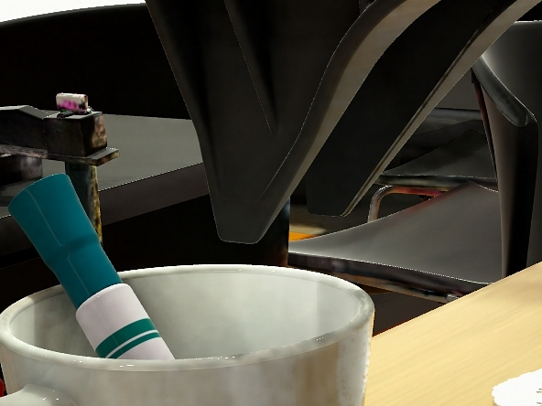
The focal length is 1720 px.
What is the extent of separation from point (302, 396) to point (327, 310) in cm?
6.0

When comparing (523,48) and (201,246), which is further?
(201,246)

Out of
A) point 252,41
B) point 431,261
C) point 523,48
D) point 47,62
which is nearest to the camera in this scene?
point 252,41

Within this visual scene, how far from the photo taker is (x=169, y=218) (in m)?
1.724

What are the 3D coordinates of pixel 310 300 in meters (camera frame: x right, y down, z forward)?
(0.011, 0.026, 0.464)

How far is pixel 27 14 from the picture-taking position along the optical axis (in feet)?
7.829

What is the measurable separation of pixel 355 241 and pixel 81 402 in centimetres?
189.5

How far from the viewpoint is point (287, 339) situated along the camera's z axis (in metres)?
0.470

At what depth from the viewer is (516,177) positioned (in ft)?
3.567

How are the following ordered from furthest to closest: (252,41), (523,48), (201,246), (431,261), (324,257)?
(431,261) > (324,257) > (201,246) > (523,48) > (252,41)

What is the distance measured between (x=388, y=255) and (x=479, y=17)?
182.7 cm

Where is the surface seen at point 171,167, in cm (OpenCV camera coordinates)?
(-4.5, -1.6, 77.7)

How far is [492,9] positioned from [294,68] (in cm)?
5.1

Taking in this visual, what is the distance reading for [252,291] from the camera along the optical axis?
475 millimetres

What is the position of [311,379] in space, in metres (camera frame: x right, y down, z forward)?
(0.010, 0.041, 0.402)

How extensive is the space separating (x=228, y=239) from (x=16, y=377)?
0.062 metres

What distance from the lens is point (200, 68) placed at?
1.365 feet

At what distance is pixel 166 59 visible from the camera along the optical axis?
1.663 metres

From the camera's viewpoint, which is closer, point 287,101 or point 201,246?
point 287,101

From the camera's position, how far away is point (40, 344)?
454mm

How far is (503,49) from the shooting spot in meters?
1.270

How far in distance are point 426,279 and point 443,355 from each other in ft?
4.237
